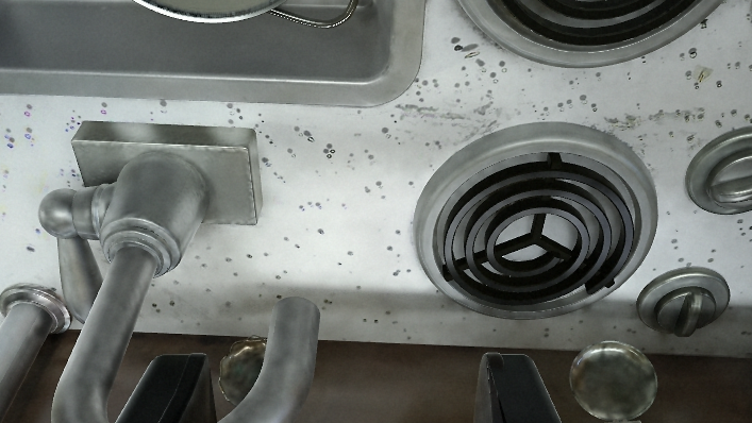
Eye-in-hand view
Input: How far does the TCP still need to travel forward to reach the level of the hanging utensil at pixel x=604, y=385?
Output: 233 millimetres
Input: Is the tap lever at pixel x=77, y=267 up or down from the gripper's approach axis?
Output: down
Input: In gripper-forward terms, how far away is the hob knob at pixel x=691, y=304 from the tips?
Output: 281 millimetres
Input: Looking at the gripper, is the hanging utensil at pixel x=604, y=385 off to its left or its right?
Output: right
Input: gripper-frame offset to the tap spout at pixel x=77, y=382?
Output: 106 millimetres to the left, 84 millimetres down and 137 millimetres forward
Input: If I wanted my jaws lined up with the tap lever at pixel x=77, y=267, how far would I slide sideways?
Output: 148 millimetres to the left
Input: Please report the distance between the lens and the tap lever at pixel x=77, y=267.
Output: 349 millimetres
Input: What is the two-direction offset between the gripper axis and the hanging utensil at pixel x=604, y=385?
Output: 126 millimetres to the right and 147 millimetres down
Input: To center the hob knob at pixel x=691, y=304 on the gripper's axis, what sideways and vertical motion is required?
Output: 189 millimetres to the right and 123 millimetres down
